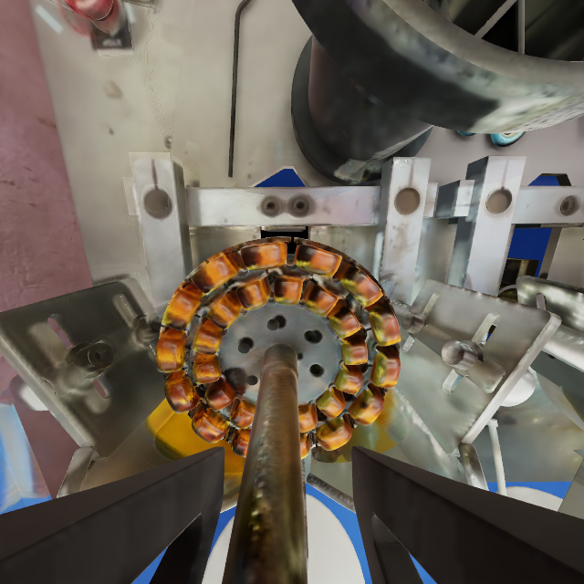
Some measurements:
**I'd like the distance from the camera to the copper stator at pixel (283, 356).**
About 10.4 cm from the camera.

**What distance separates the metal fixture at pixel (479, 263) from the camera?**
About 18.2 cm from the camera.

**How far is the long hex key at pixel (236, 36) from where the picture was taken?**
About 18.1 cm.

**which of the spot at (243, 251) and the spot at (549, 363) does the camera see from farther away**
That's the spot at (549, 363).

